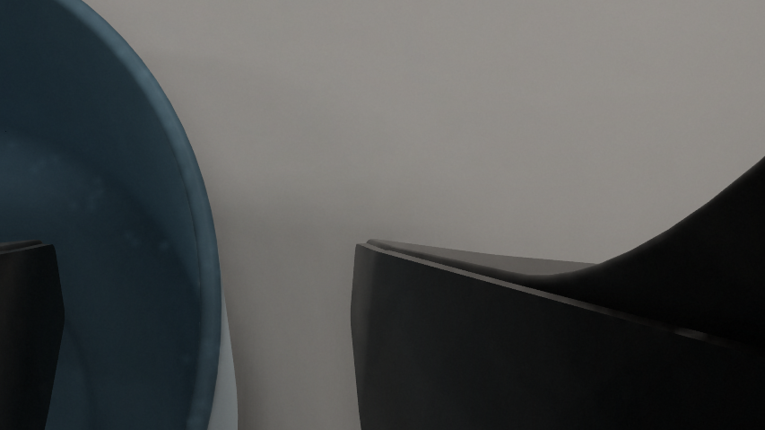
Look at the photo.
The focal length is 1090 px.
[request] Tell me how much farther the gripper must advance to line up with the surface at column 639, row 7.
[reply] 0.081 m
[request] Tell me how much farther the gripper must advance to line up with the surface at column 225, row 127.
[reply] 0.065 m
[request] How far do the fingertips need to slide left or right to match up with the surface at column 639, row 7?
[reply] Right by 0.073 m
